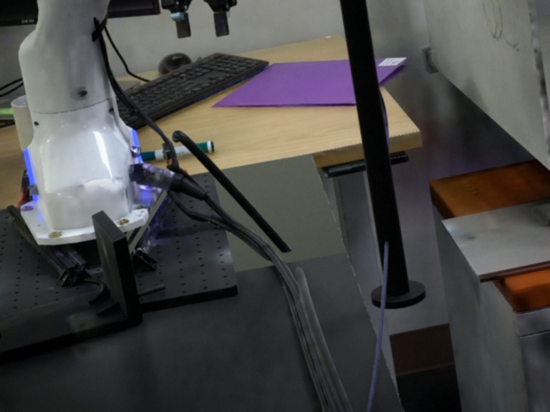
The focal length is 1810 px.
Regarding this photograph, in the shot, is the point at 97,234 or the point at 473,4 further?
the point at 473,4

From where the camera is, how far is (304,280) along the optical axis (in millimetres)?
2108

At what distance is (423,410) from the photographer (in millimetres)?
3698

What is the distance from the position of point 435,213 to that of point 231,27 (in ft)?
1.97

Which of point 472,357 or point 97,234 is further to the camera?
point 472,357

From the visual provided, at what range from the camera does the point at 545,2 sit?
3.67m

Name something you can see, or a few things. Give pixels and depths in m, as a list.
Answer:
- purple rectangle (336,80): 3.203 m
- black keyboard (199,77): 3.337 m

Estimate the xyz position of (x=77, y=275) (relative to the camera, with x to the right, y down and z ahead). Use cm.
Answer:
(-23.9, 8.5, 219.7)

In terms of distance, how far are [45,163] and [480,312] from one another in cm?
105.1

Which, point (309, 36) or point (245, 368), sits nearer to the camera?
point (245, 368)

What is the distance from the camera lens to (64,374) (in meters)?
1.98

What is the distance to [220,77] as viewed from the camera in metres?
3.32

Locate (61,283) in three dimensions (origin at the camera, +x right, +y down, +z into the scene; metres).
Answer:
(-0.261, 0.095, 2.209)

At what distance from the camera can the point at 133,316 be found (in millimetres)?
2076

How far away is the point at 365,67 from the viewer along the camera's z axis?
1932mm

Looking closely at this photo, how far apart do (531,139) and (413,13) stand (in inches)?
28.57

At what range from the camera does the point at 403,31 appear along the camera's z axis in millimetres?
3649

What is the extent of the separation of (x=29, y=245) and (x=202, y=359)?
0.49 m
